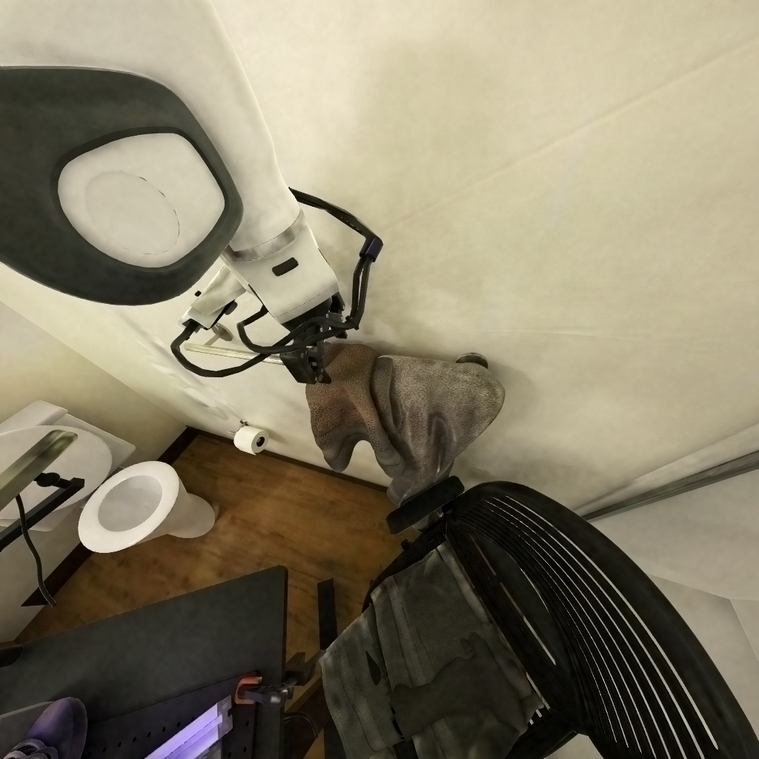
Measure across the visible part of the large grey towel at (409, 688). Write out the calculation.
Physical span ≈ 44.9 cm
Edge pixels: (338, 731), (501, 634)
Apparent span = √((501 - 338)² + (731 - 634)²) = 190 px
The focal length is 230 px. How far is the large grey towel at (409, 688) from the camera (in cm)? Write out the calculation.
Depth = focal length · physical span / apparent span = 230 · 44.9 / 190 = 54.4 cm
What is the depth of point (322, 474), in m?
1.445
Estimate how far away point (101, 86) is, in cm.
9.5
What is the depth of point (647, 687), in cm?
35.9
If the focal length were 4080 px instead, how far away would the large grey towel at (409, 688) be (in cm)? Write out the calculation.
Depth = focal length · physical span / apparent span = 4080 · 44.9 / 190 = 964.2 cm
